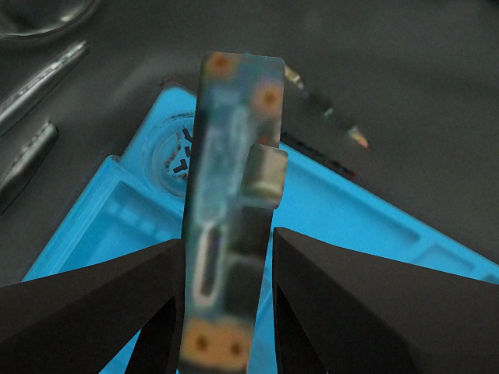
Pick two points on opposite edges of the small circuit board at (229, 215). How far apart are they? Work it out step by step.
True span ≈ 2.1 cm
Edges: (184, 210), (271, 220)
Span in the image = √((271 − 184)² + (220 − 210)²) = 88 px
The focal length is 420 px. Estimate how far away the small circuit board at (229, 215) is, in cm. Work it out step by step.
Distance = focal length × true span / span in the image = 420 × 2.1 / 88 = 10.0 cm
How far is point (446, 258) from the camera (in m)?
0.18
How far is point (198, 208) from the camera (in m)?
0.10
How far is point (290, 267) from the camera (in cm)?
6.4
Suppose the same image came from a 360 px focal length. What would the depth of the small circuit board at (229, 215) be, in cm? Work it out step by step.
Distance = focal length × true span / span in the image = 360 × 2.1 / 88 = 8.6 cm
